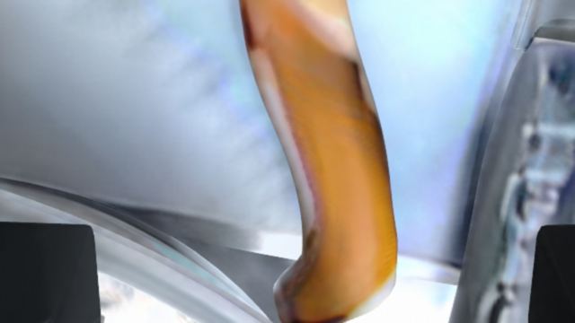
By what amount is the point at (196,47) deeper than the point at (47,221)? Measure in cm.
9 cm
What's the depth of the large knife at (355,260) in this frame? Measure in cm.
20 cm
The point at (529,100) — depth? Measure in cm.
19 cm
